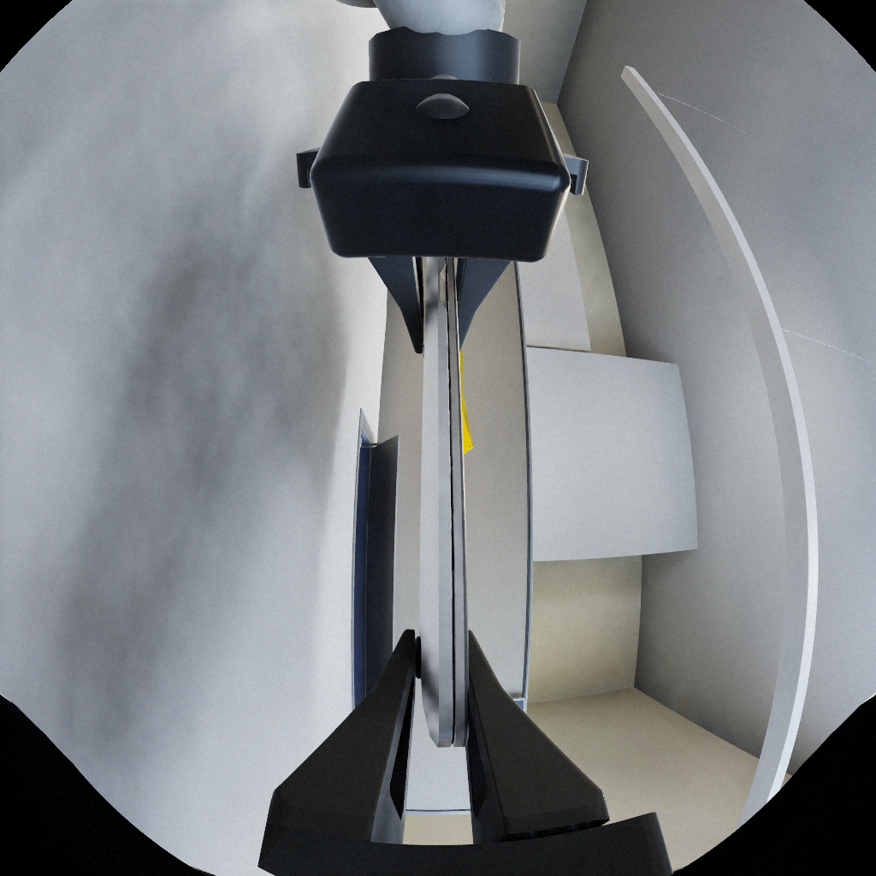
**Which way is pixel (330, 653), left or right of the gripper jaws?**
Left.

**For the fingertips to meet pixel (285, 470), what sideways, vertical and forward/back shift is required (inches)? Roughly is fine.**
Left by 3 inches / up by 0 inches / forward by 4 inches.

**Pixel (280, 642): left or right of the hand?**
Left.

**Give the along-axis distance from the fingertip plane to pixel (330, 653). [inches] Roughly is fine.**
5 inches.

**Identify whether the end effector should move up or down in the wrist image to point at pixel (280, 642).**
Down.

